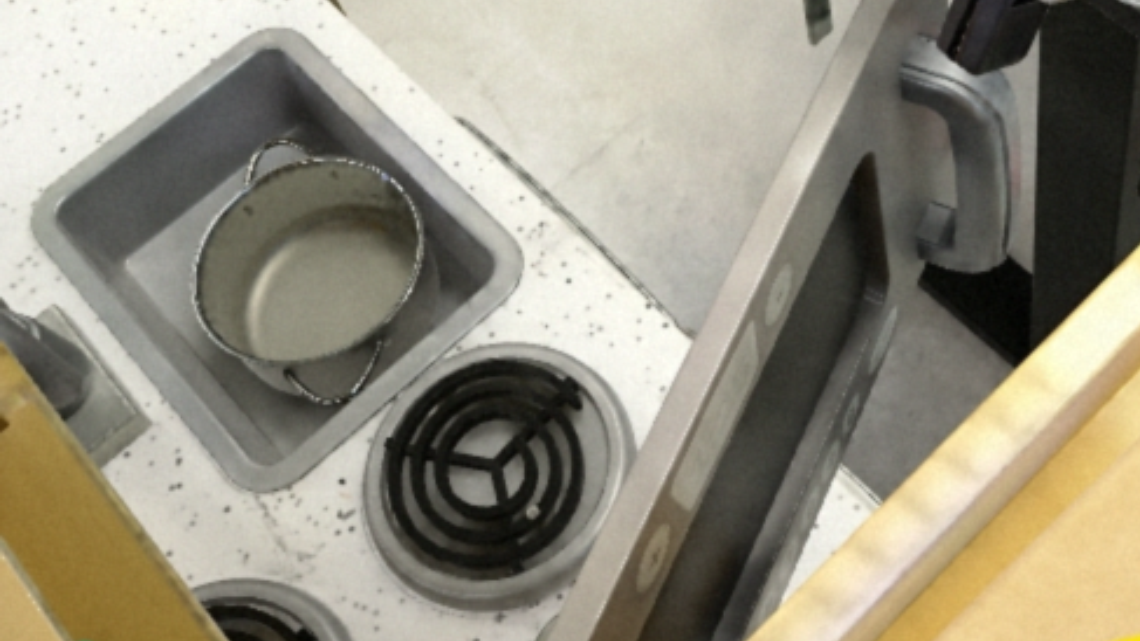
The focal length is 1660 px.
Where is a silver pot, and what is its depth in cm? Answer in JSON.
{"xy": [347, 300], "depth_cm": 95.6}
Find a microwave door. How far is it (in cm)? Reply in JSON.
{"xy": [689, 579], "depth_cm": 44.3}
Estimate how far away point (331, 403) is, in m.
0.857
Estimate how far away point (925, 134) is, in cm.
51.6
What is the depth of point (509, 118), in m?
1.629
